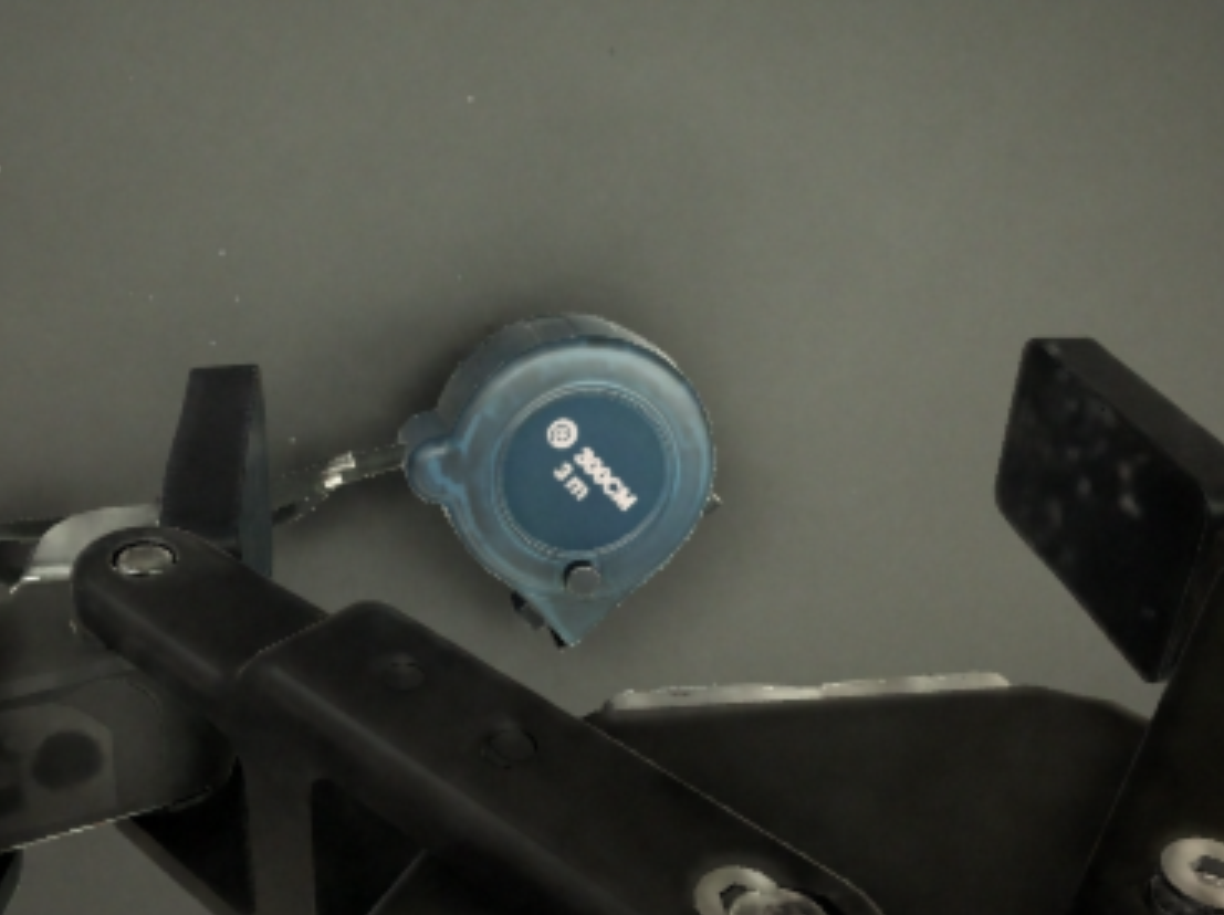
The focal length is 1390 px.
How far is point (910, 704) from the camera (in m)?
0.097
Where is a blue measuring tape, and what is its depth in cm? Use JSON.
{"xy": [532, 416], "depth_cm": 29.2}
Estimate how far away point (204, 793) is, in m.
0.119
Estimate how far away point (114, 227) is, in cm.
29.9
